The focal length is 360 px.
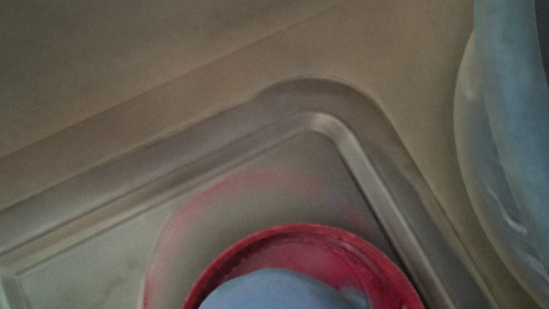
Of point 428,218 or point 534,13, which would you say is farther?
point 428,218

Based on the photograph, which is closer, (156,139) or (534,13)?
(534,13)

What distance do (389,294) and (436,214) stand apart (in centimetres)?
3.6

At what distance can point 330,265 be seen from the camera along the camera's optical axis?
14.0cm

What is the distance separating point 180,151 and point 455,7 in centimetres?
14.0

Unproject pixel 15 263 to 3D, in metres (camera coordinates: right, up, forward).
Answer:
(-0.101, -0.043, 0.139)

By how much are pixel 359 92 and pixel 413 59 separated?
0.03 meters

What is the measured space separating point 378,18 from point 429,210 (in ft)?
0.29

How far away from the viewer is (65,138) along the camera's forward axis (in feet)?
0.49

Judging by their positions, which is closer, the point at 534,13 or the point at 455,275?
the point at 534,13

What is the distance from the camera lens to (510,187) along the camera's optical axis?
0.07 meters

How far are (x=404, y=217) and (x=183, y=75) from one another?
0.11 meters

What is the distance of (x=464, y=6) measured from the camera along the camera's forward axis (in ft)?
0.54

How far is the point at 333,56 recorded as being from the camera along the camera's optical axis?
159mm

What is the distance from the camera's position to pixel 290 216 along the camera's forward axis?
0.480ft

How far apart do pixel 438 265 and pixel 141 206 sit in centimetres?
12.0

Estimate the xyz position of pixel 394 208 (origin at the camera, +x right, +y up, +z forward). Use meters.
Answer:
(0.048, -0.022, 0.143)

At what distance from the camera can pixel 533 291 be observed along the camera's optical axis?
11.9cm

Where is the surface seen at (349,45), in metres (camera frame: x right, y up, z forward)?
(0.033, 0.049, 0.160)

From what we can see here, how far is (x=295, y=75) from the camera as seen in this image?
6.18 inches

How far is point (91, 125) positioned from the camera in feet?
0.50
